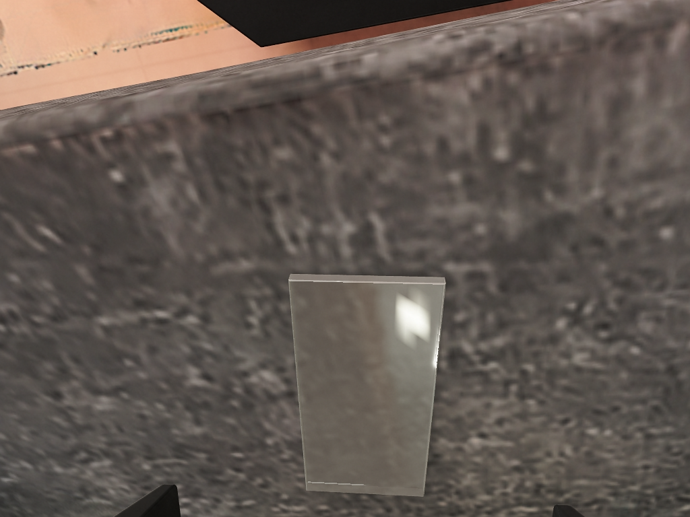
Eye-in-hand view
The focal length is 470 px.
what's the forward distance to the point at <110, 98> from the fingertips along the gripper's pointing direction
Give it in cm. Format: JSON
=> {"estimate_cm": 2.0}
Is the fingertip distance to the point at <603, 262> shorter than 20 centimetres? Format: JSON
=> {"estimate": true}
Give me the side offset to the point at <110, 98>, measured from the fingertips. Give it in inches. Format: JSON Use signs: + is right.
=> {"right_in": -2.1}
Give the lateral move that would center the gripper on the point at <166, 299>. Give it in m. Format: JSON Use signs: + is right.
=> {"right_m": -0.048}
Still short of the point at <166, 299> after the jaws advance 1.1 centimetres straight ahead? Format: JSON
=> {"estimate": true}
